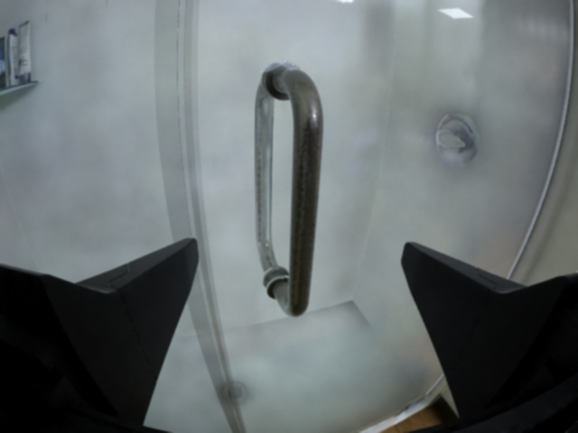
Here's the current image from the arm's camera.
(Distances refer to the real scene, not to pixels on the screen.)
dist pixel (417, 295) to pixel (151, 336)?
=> approximately 94 mm
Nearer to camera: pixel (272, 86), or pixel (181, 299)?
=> pixel (181, 299)
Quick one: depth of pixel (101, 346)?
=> approximately 48 mm
